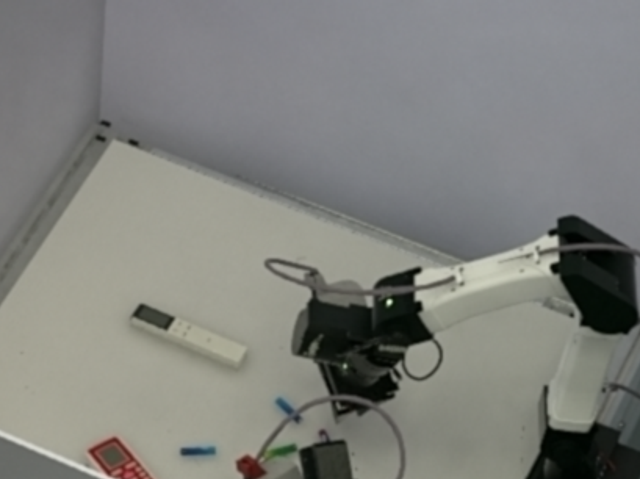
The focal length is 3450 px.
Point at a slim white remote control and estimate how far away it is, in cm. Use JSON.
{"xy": [233, 351], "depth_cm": 434.9}
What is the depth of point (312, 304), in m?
4.05
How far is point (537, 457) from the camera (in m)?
4.35
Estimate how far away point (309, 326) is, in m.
4.03
